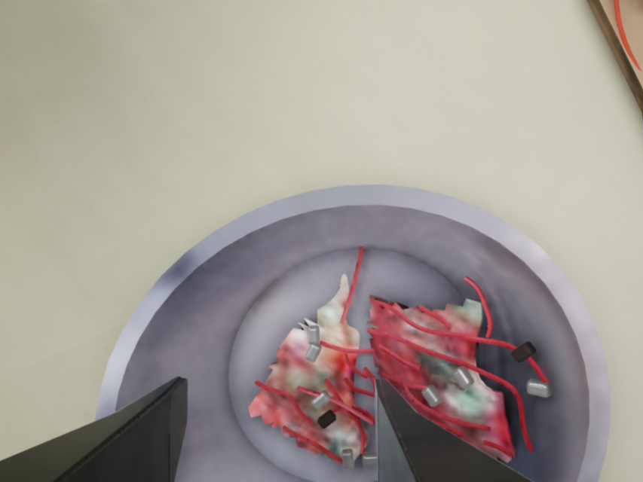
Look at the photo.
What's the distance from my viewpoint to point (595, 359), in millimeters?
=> around 127 millimeters
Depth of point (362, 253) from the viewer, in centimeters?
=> around 18.0 centimeters
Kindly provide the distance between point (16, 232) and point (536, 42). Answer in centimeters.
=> around 18.9 centimeters
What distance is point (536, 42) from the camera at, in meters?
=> around 0.171 meters
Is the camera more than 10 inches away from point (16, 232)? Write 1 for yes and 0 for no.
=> 0
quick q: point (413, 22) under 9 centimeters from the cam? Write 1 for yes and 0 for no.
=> 0
